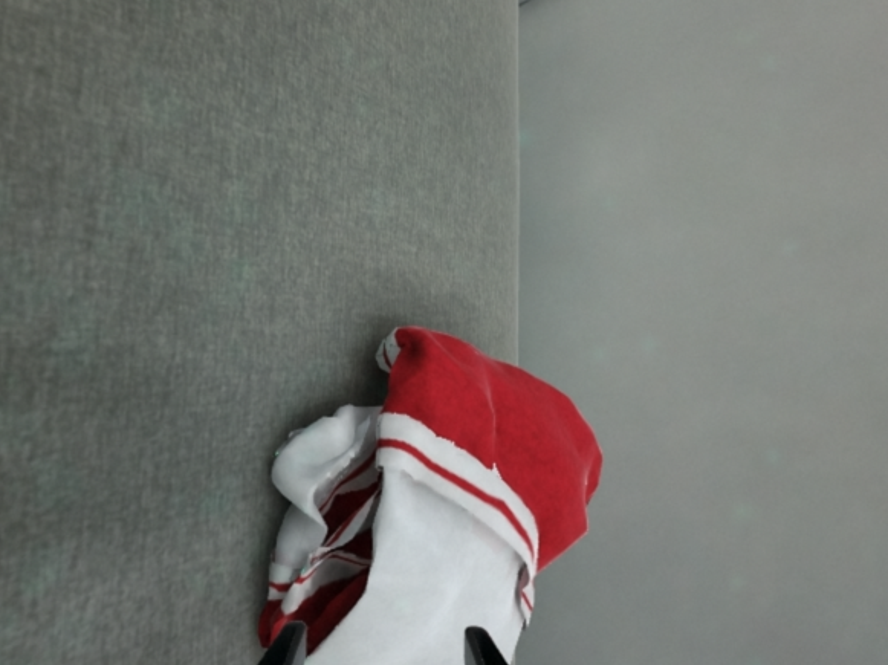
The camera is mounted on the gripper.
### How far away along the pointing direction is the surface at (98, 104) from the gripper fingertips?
About 0.8 in along the axis.

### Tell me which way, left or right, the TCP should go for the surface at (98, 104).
Left.

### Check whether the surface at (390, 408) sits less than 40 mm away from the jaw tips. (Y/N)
N.

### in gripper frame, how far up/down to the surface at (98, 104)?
It's 5.8 in up.

